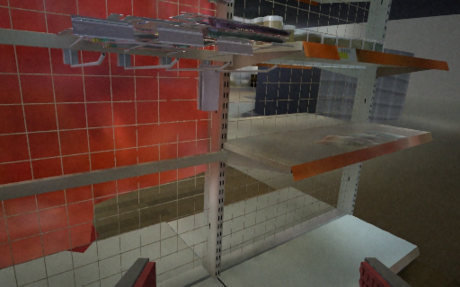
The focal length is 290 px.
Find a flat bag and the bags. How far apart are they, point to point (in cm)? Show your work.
Flat bag: at (362, 142), depth ≈ 95.1 cm
Bags: at (323, 142), depth ≈ 95.1 cm
Difference in the image plane ≈ 12.9 cm
Depth difference = 95.1 - 95.1 = 0.0 cm
Total distance = √(difference in the image plane² + depth difference²) = √(12.9² + 0.0²) = 12.9 cm
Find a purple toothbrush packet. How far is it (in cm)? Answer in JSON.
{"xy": [214, 21], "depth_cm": 44.4}
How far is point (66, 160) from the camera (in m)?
0.732
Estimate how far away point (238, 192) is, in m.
2.096
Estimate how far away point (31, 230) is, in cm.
72.0
